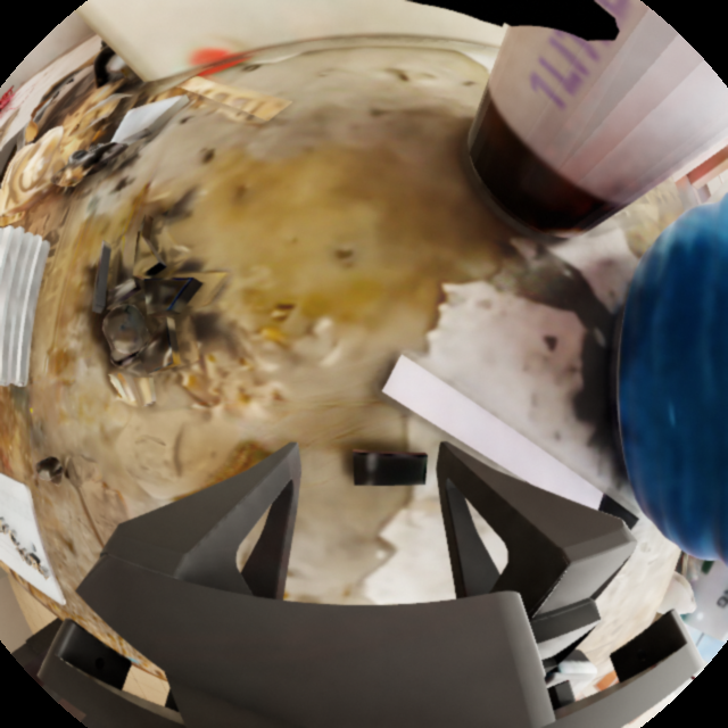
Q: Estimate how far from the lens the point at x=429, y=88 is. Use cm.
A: 15.0 cm
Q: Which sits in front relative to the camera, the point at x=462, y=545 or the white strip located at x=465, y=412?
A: the point at x=462, y=545
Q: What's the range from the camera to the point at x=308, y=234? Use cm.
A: 14.3 cm
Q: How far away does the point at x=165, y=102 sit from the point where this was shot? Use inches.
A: 5.6 in
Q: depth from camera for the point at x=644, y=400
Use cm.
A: 9.7 cm
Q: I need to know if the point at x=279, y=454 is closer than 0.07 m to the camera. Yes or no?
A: no
